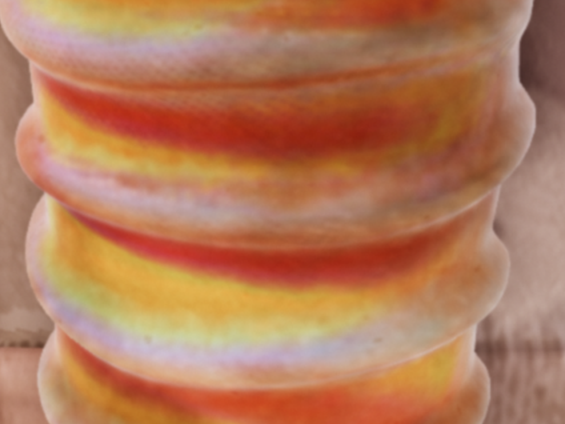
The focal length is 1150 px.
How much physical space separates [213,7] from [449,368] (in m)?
0.054

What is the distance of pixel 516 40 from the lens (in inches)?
5.32

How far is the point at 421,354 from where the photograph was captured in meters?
0.134

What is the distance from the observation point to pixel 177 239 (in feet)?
0.420

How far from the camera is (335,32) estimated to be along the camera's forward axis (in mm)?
115

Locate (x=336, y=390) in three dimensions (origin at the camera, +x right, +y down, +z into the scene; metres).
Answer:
(0.006, 0.020, 0.134)

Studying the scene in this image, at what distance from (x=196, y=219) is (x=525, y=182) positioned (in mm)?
57

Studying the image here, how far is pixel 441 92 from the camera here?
125mm

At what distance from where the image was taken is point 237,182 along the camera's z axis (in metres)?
0.124

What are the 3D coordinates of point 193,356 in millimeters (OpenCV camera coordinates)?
(-10, 16, 131)

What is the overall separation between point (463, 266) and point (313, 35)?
3.7 centimetres

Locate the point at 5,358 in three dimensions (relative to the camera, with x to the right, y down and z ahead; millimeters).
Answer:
(-42, 22, 176)

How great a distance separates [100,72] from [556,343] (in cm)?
8.6

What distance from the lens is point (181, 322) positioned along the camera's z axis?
0.133m

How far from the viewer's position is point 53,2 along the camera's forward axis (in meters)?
0.126

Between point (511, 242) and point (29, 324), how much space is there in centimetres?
7.3

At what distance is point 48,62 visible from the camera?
0.413 feet
